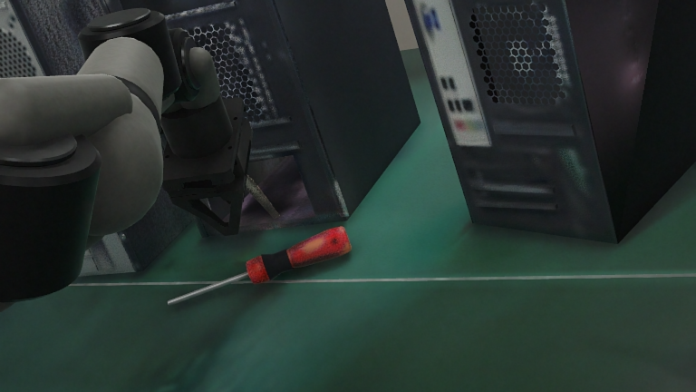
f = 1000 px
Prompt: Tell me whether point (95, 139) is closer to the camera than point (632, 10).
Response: yes

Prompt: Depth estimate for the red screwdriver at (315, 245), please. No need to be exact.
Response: Depth: 99 cm.

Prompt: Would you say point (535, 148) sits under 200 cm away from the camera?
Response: yes

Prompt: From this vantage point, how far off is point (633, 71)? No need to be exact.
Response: 86 cm, roughly.

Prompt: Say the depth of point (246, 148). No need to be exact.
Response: I'd say 90 cm.

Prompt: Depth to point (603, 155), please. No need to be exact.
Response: That's 84 cm.

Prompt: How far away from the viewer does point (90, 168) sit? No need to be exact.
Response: The camera is 46 cm from point (90, 168).

